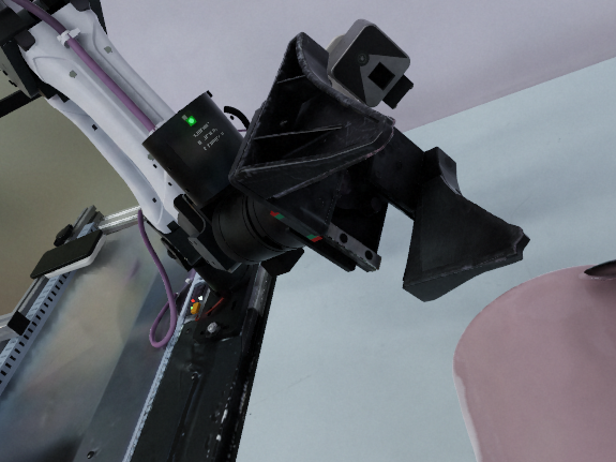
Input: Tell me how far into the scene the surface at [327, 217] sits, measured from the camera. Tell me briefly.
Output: About 284mm from the camera.
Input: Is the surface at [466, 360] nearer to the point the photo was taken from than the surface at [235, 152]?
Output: Yep.
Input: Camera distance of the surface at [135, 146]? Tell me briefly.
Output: I'd estimate 420mm.
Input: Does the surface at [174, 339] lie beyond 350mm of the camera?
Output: Yep.
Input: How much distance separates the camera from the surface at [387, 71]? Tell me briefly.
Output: 358mm or so.
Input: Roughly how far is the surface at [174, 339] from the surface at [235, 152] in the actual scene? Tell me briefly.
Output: It's about 440mm.
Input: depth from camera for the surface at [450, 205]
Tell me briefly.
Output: About 300mm.
